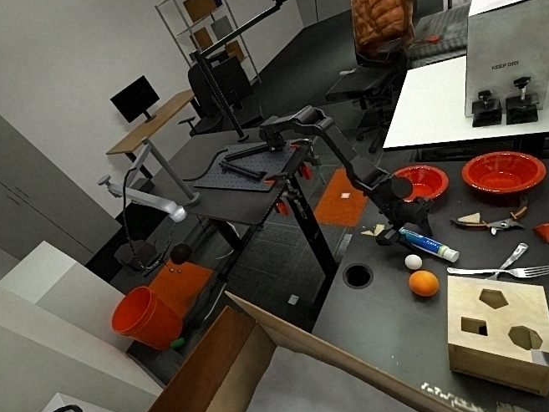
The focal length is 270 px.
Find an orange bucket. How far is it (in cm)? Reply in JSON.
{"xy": [135, 321], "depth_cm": 192.0}
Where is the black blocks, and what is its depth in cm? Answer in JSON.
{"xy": [491, 108], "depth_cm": 106.9}
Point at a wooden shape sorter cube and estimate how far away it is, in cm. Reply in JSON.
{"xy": [511, 350], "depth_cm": 45.0}
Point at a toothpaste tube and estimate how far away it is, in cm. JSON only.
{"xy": [449, 255], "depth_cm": 70.6}
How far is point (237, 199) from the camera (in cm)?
106.1
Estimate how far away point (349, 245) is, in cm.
90.0
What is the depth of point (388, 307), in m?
0.714
